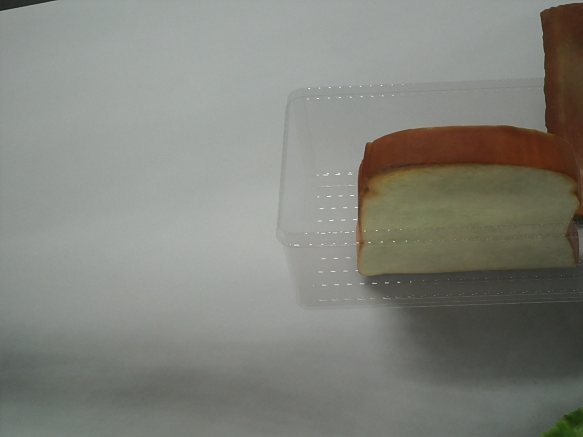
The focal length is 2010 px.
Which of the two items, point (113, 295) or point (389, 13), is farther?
point (389, 13)

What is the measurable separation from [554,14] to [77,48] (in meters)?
0.323

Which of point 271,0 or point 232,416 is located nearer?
point 232,416

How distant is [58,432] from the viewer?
36.62 inches

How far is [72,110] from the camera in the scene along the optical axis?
3.810 ft

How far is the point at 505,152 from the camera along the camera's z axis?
0.879 metres

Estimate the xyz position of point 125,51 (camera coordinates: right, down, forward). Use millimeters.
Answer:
(-100, -101, 1213)

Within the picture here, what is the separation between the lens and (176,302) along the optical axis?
1.005m

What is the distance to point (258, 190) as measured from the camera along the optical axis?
108.1 centimetres

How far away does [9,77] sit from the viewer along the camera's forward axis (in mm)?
1198

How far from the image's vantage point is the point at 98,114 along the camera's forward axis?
1156 mm

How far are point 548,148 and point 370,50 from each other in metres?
0.319

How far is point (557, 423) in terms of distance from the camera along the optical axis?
83.4 cm

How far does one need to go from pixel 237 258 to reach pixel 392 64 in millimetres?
203

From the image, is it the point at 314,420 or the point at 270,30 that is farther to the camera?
the point at 270,30

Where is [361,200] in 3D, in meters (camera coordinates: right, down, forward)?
(0.032, -0.008, 0.919)

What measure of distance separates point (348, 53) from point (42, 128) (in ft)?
0.615
